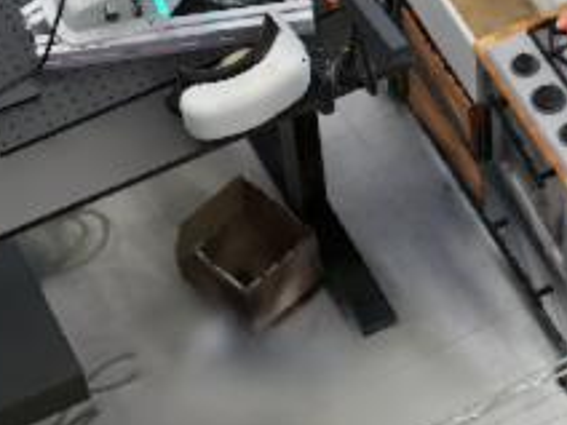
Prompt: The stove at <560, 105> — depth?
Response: 4.01 m

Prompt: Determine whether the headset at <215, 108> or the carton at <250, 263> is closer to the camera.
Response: the headset

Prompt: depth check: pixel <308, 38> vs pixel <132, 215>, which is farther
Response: pixel <132, 215>

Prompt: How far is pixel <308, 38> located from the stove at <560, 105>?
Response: 0.42 m

